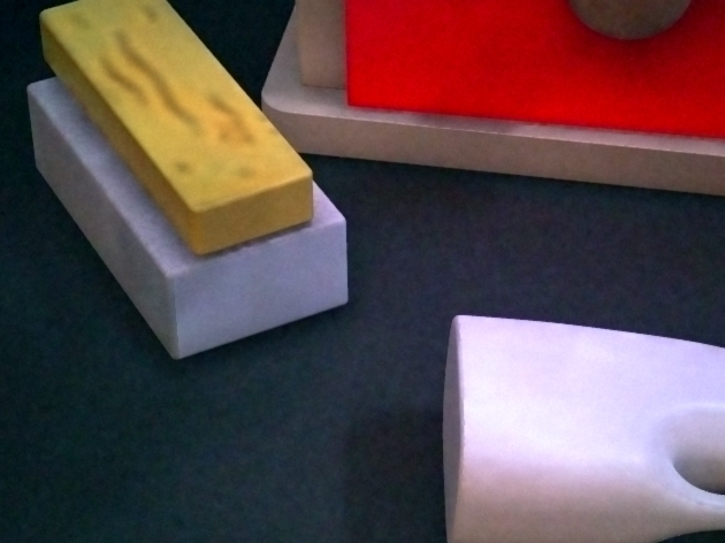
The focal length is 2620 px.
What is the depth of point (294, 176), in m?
0.478
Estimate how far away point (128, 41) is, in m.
0.512
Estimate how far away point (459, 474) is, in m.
0.432
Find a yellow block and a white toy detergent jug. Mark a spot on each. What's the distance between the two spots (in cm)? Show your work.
Yellow block: at (128, 97), depth ≈ 49.8 cm
White toy detergent jug: at (671, 437), depth ≈ 44.2 cm
Difference across the image ≈ 11.6 cm
Depth difference = 49.8 − 44.2 = 5.6 cm
Distance = √(difference across the image² + depth difference²) = √(11.6² + 5.6²) = 12.9 cm
